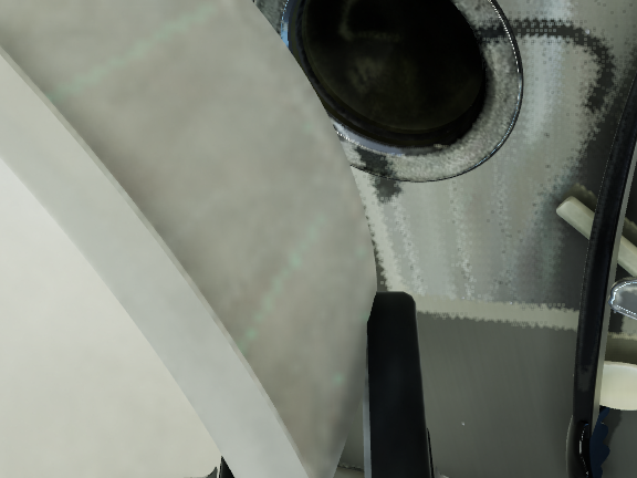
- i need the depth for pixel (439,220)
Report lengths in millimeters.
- The camera is 427 mm from pixel (439,220).
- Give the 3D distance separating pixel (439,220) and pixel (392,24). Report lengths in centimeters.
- Estimated: 8.9 cm.
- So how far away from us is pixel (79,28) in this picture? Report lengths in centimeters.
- It's roughly 8.8 cm from the lens.
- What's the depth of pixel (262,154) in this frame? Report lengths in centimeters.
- Estimated at 10.0 cm.
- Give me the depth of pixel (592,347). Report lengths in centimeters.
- The camera is 39.2 cm from pixel (592,347).
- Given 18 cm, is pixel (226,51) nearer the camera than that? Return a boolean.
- True
